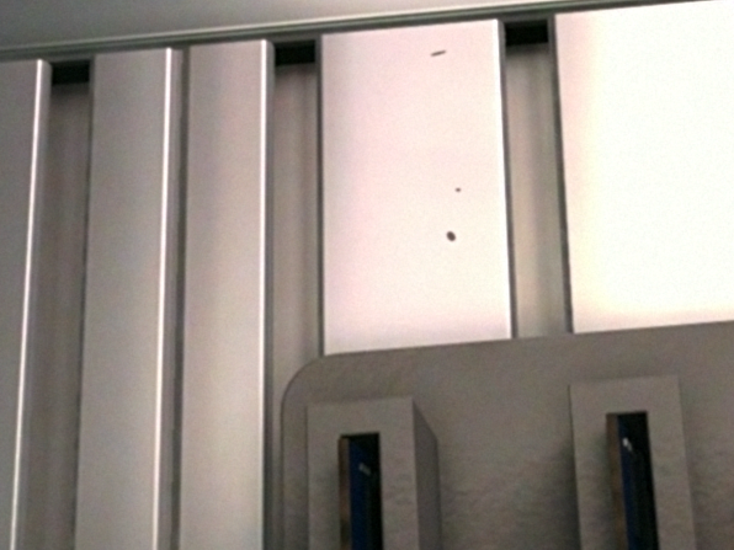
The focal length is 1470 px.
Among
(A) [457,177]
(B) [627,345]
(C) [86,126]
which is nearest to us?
(B) [627,345]

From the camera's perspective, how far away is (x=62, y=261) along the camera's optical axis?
0.259 m

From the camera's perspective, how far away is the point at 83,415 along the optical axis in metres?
0.239

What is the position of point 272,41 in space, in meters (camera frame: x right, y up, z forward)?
(-0.016, 0.040, 0.258)

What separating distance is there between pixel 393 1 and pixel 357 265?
1.88 inches

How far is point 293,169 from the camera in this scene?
257 mm

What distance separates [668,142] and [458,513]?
70 mm

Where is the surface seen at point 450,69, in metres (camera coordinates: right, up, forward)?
(0.014, 0.034, 0.248)

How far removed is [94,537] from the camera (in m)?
0.233

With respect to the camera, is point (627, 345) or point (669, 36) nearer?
point (627, 345)

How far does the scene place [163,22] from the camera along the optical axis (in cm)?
26.0

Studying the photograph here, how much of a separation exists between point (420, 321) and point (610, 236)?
0.033m

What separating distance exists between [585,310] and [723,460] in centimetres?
3.3

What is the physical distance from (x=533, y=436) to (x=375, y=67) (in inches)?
2.82

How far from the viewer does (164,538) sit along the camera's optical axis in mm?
231

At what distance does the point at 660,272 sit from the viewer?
0.755 ft

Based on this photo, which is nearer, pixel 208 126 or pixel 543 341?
pixel 543 341

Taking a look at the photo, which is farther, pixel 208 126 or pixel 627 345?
pixel 208 126

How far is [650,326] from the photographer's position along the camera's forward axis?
22.7 cm

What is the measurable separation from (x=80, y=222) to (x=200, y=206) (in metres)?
0.026

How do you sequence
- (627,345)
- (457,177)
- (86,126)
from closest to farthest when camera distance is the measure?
(627,345), (457,177), (86,126)

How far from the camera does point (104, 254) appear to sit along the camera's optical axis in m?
0.248

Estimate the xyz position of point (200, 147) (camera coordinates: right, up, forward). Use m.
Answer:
(-0.028, 0.022, 0.251)
